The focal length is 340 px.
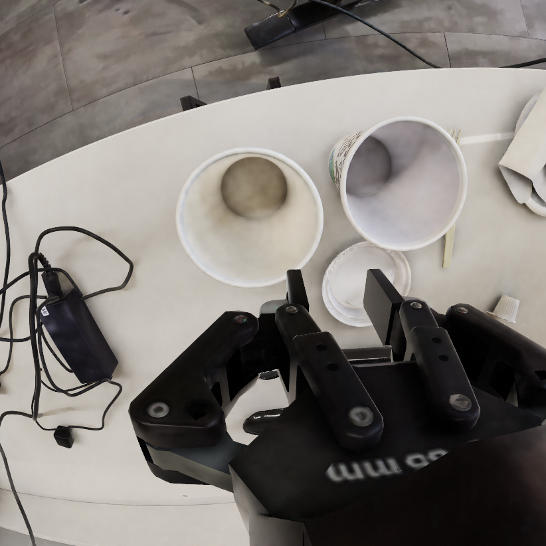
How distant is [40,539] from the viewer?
452 millimetres

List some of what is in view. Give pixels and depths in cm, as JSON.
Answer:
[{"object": "black charger", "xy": [67, 334], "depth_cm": 32.3}, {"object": "napkin", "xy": [522, 151], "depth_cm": 26.4}, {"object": "paper cup", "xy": [384, 173], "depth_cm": 29.8}]

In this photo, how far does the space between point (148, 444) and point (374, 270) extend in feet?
0.415

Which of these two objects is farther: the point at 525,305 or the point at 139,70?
the point at 139,70

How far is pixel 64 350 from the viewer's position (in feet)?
1.088

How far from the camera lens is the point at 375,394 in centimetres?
8.5

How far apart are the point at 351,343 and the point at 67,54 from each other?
1310mm

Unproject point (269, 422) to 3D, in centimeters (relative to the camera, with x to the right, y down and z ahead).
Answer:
(-0.5, 18.8, 40.5)

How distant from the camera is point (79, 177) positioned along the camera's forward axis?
0.291 meters

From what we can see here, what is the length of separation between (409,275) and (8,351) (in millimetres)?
523

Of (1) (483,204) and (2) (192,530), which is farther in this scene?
(2) (192,530)

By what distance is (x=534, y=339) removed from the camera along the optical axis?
1.337ft

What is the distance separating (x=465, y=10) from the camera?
886mm

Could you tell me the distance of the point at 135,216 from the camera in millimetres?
311

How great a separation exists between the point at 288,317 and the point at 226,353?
0.027 meters

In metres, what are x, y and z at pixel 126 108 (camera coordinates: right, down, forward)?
(-0.508, -0.561, 1.015)

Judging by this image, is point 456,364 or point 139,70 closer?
point 456,364

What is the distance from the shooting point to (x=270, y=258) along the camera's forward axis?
24.5 centimetres
